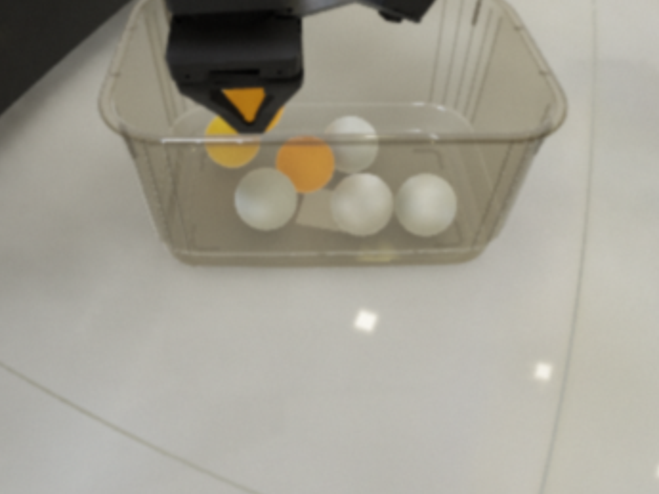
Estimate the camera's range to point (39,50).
Approx. 0.459 m.
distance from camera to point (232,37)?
Approx. 0.293 m.
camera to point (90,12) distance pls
Approx. 0.509 m.
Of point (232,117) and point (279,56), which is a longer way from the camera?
Point (232,117).
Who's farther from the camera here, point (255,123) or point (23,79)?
Point (23,79).
